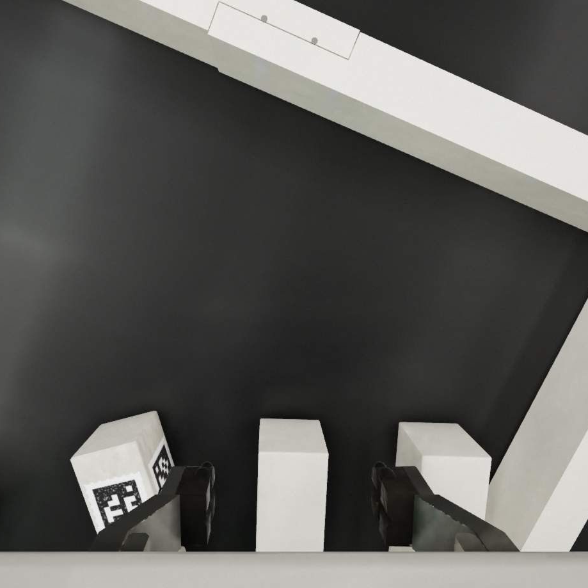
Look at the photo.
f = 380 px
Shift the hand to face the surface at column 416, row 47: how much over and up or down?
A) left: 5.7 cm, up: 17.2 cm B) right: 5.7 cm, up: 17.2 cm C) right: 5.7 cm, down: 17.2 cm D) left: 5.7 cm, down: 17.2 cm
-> B) right: 5.7 cm, up: 17.2 cm
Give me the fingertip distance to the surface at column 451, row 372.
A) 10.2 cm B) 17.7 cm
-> A) 10.2 cm
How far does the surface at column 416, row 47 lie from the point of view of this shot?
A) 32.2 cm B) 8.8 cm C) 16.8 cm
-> C) 16.8 cm
